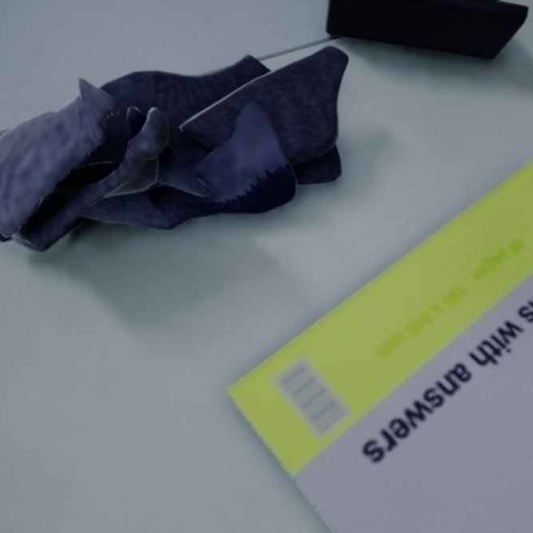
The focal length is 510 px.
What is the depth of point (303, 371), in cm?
19.6
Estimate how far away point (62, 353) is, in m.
0.207
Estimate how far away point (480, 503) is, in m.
0.169
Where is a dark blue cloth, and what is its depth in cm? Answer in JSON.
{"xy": [131, 154], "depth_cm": 18.1}
